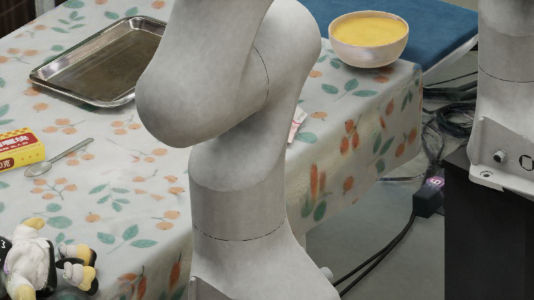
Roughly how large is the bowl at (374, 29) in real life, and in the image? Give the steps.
Real size: about 11.3 cm
Opposite edges: (329, 38), (407, 38)
Apparent size = 407 - 329 = 78 px
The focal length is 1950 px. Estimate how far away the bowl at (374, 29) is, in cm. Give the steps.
Depth = focal length * real size / apparent size = 1950 * 11.3 / 78 = 282.5 cm
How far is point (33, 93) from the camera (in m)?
2.863
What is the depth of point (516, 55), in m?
2.467
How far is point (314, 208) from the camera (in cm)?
273.0
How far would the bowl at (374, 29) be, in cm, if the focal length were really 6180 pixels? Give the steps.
Depth = focal length * real size / apparent size = 6180 * 11.3 / 78 = 895.3 cm
